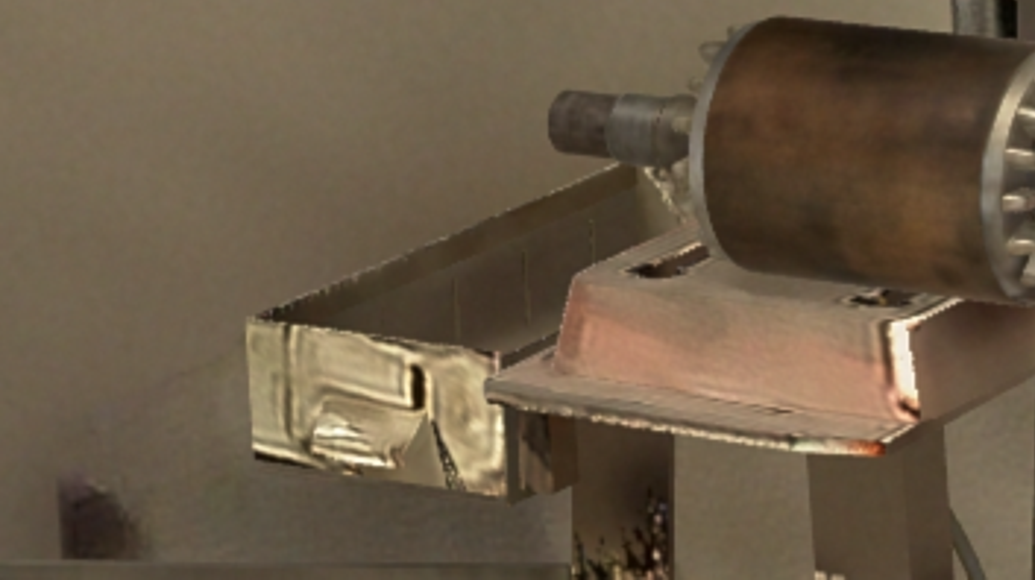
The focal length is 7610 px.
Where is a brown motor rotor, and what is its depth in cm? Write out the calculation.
Pixel: (886, 106)
Endpoints: (944, 295), (976, 35)
Size in pixels = √((976 − 944)² + (295 − 35)²) = 262 px
Actual size ≈ 10.6 cm
Depth = focal length × actual size / size in pixels = 7610 × 10.6 / 262 = 307.9 cm
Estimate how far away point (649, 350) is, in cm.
312.8
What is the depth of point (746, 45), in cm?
310.1
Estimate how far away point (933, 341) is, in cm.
306.8
